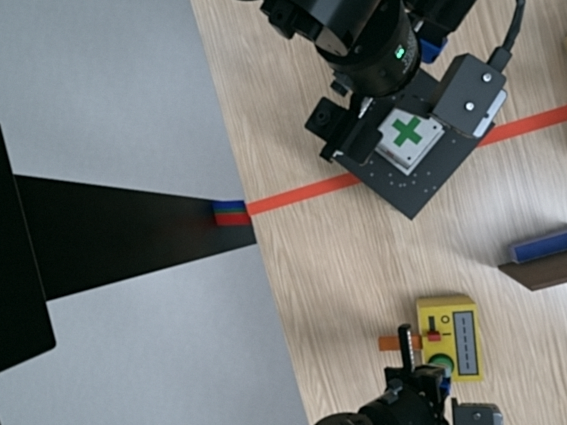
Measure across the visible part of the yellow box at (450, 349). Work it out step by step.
True span ≈ 11.1 cm
Edge pixels: (445, 297), (453, 381)
Span in pixels = √((453 − 445)² + (381 − 297)²) = 84 px
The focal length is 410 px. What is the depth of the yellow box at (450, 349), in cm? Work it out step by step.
Distance from the camera = focal length × true span ÷ span in pixels = 410 × 11.1 ÷ 84 = 54.2 cm
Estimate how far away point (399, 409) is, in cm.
39.0
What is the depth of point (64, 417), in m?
1.723
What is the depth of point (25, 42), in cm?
152.8
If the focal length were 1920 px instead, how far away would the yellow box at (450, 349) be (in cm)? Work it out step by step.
Distance from the camera = focal length × true span ÷ span in pixels = 1920 × 11.1 ÷ 84 = 253.7 cm
